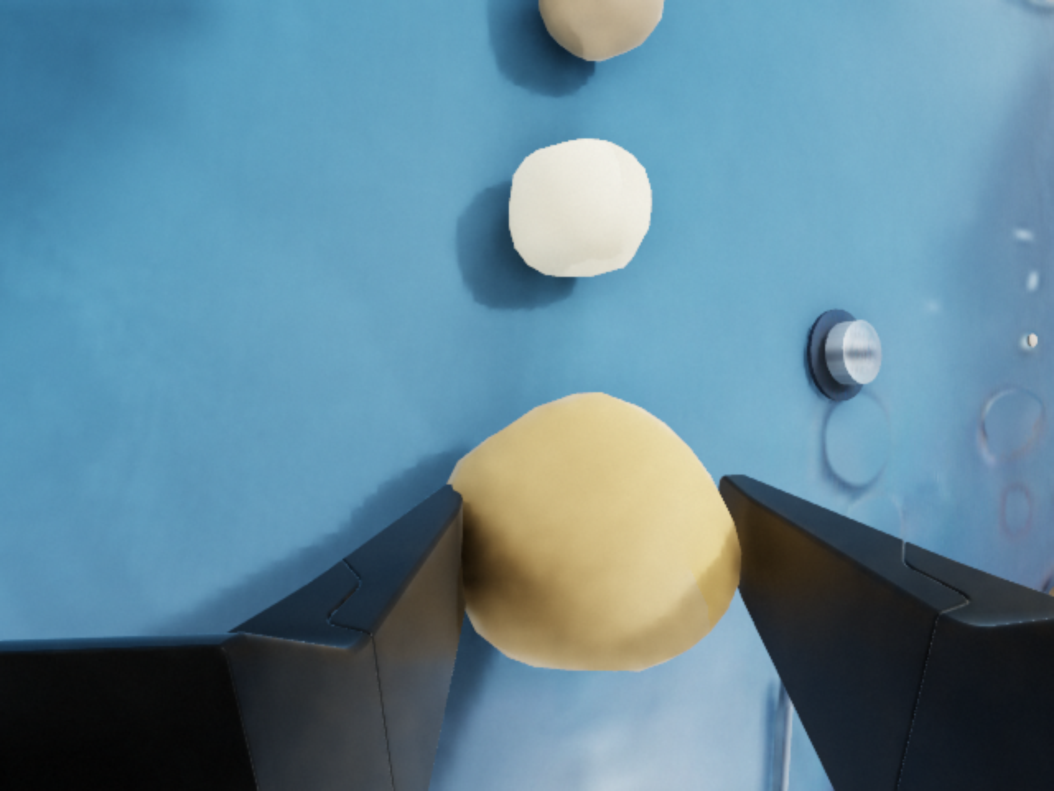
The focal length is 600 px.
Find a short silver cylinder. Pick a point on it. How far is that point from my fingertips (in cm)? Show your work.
Where the fingertips would meet: at (584, 507), depth: about 11.2 cm
Short silver cylinder: at (862, 345), depth: about 18.9 cm
Ahead = object depth - fingertip depth = 18.9 - 11.2 = 7.7 cm
Right of the fingertips: about 9.4 cm
Down from the fingertips: about -3.6 cm
Straight-line distance = sqrt(ahead^2 + right^2 + down^2) = sqrt(7.7^2 + 9.4^2 + (-3.6)^2) = 12.7 cm
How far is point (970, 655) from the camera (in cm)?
5.5
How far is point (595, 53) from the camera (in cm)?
14.2
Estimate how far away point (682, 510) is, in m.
0.09
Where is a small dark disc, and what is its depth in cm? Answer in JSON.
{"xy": [817, 356], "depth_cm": 19.0}
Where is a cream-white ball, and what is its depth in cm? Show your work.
Pixel: (557, 191)
Edges: (509, 207), (650, 207)
Size in pixels = 650 - 509 = 141 px
Real size: about 3.0 cm
Depth = focal length * real size / size in pixels = 600 * 3.0 / 141 = 12.8 cm
